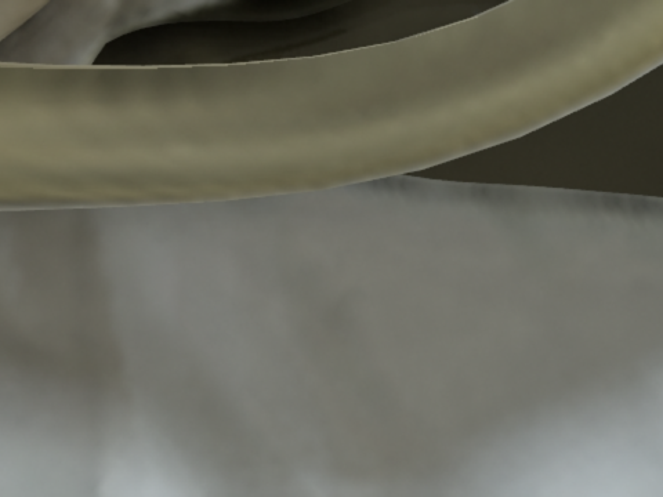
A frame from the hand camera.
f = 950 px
> Need depth of the spot at pixel [194, 285] from the camera. A rough figure will do. Answer in a sentence.
Relative to the camera, the spot at pixel [194, 285] sits at a depth of 11 cm.
> What is the distance between the camera and the spot at pixel [620, 156]? A rough figure will do. Answer in a sentence.
The spot at pixel [620, 156] is at a depth of 14 cm.
> distance from camera to the spot at pixel [112, 21]? A rough figure will do. Answer in a sentence.
Looking through the camera, the spot at pixel [112, 21] is about 12 cm away.
> How far into the scene is the spot at pixel [69, 46], counting from the camera? A rough figure will do. Answer in a sentence.
The spot at pixel [69, 46] sits 12 cm from the camera.
> What is the Euclidean distance between the spot at pixel [112, 21] and the spot at pixel [44, 0]? A rough figure will do. Answer in a sentence.
distance from the spot at pixel [112, 21] to the spot at pixel [44, 0] is roughly 1 cm
> If I'm looking through this camera, how far away is the spot at pixel [249, 218]? A rough figure will do. Answer in a sentence.
The camera is separated from the spot at pixel [249, 218] by 11 cm.
> Guess how far the spot at pixel [191, 470] is from the lens. A rough figure will do. Answer in a sentence.
The spot at pixel [191, 470] lies at roughly 10 cm from the camera.
> Estimate the camera's range to the spot at pixel [44, 0]. A rough figure will do. Answer in a sentence.
The spot at pixel [44, 0] has a depth from the camera of 11 cm.
